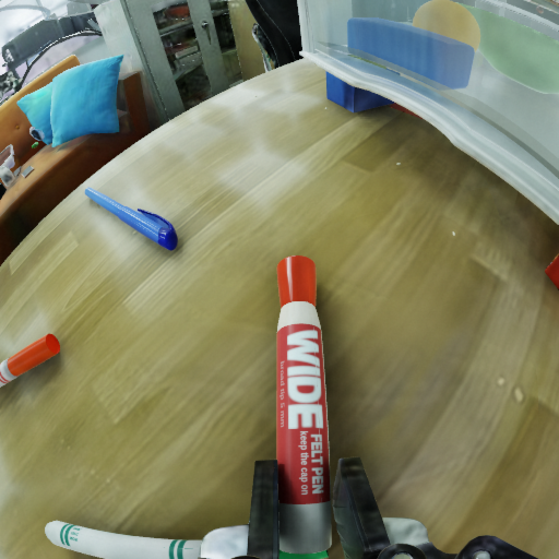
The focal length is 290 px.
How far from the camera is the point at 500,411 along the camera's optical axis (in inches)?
3.64

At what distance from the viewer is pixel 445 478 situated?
0.083 meters

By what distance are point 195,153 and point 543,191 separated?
0.238 meters

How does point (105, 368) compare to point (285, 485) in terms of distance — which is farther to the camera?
point (105, 368)

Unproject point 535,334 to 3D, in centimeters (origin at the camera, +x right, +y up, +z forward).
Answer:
(13.5, -2.9, 10.6)

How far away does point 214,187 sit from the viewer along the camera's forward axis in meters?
0.188

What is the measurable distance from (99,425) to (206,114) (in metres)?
0.288

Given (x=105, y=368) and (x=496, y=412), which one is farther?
(x=105, y=368)

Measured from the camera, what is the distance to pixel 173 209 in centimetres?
18.2

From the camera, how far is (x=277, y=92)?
26.7 centimetres

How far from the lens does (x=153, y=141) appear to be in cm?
24.4

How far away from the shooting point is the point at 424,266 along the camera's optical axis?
5.36 inches

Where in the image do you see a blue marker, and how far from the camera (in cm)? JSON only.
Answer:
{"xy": [102, 198], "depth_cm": 19.0}

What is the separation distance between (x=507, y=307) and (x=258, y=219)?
0.150m

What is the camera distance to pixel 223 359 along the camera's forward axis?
124mm

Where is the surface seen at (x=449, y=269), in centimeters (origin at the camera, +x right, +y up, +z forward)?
(9.0, 0.6, 13.3)

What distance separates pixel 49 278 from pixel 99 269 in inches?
2.18
